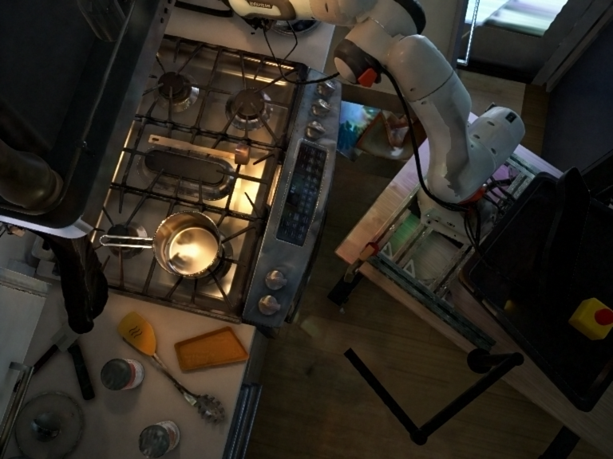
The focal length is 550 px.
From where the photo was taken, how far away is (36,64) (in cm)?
70.8

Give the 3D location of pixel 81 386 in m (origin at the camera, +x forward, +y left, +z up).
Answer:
(1.416, 0.580, -0.405)

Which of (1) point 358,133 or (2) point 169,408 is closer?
(2) point 169,408

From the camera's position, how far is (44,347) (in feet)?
4.779

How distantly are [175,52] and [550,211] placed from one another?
114.0 cm

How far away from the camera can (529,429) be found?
88.97 inches

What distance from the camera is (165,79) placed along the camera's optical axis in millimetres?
1643

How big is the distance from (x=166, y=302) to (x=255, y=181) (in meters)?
0.410

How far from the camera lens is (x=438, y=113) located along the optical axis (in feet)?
3.652

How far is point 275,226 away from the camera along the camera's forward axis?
1.511m

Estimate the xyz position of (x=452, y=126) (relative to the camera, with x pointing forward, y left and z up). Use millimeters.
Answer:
(1122, -299, 211)

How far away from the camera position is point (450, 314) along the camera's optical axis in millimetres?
1461

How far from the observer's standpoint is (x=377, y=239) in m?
1.519

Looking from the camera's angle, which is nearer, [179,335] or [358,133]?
[179,335]

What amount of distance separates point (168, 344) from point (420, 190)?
80.2cm

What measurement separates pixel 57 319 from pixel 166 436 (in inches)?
17.82

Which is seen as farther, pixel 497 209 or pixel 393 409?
pixel 497 209
